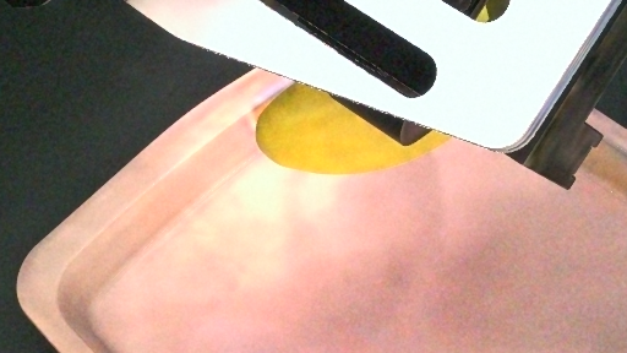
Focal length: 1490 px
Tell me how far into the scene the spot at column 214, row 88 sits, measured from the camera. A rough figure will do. The range from the camera to the spot at column 214, row 88 is 44 cm.
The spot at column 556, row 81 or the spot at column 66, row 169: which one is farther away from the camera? Between the spot at column 556, row 81 and the spot at column 66, row 169, the more distant from the lens is the spot at column 66, row 169.
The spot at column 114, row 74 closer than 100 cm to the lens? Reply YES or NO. YES.
